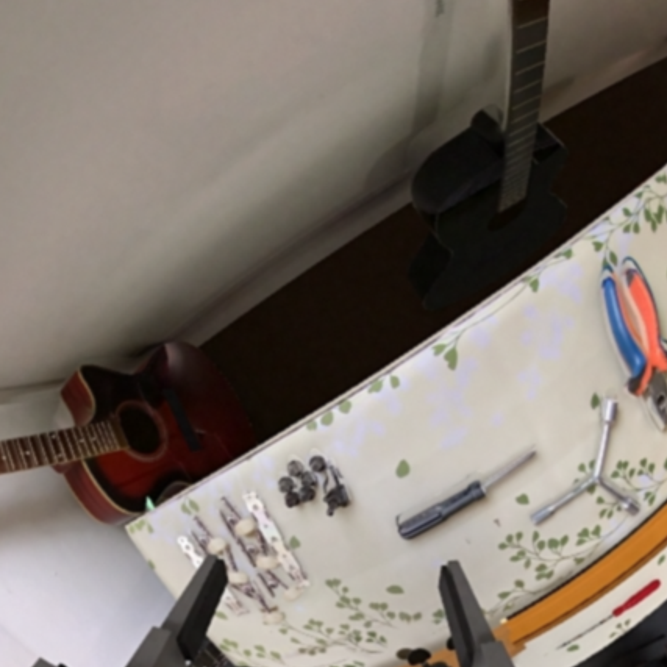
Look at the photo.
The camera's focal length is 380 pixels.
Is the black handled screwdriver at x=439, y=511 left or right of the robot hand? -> Right.
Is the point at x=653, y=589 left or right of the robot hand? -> Right.
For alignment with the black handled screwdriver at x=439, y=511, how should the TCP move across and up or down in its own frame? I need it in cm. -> 8 centimetres to the right; 7 centimetres down.
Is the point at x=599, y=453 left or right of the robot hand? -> Right.
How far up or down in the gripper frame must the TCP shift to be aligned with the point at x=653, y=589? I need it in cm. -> 21 centimetres down.
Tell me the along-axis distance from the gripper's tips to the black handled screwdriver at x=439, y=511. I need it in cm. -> 16 centimetres.
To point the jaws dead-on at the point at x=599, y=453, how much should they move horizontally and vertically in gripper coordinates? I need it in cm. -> 23 centimetres to the right; 4 centimetres down.
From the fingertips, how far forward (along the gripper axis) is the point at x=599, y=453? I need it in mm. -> 158 millimetres.
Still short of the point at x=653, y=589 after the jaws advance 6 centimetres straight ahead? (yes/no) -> Yes.
